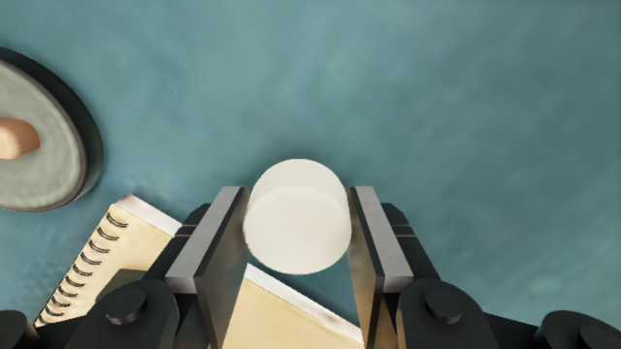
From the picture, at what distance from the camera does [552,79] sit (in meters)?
0.092

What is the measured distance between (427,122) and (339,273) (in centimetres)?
7.9

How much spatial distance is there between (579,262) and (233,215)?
160 millimetres

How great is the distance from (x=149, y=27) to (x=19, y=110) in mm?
53

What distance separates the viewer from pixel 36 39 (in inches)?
3.38

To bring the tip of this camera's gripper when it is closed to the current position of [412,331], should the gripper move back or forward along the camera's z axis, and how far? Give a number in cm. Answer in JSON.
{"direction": "back", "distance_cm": 4.2}

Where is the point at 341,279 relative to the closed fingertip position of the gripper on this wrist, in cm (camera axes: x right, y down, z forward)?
(1.8, 3.6, 5.1)

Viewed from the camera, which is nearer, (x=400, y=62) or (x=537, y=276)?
(x=400, y=62)

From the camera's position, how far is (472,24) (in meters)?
0.085

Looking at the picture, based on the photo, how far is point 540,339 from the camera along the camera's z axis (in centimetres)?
3.7

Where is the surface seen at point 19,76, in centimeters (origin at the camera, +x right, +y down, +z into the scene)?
(-8.9, -3.0, 8.2)

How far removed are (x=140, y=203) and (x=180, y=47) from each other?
0.206 feet

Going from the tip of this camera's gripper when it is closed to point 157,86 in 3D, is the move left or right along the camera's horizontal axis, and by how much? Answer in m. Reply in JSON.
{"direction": "left", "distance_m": 0.048}

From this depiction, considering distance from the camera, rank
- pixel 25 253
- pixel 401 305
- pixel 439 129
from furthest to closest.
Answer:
pixel 25 253 > pixel 439 129 > pixel 401 305

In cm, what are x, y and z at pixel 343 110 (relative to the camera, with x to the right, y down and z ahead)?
(1.2, -2.3, 9.6)

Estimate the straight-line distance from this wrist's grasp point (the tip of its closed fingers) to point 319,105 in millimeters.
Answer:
43

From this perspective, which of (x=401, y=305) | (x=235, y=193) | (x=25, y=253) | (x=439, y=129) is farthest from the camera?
(x=25, y=253)

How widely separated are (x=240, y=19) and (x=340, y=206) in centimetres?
6.5

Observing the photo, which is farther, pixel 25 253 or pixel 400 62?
pixel 25 253

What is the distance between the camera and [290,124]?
0.322ft

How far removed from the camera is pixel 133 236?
10.7cm

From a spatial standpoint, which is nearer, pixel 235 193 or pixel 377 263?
pixel 377 263

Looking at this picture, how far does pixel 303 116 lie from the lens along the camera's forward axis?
0.097 meters

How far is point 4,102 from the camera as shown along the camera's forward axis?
0.090 meters

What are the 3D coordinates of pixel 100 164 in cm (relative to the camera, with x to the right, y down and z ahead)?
(-7.9, -0.4, 10.2)

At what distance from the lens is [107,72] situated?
90 millimetres

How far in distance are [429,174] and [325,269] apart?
6.4cm
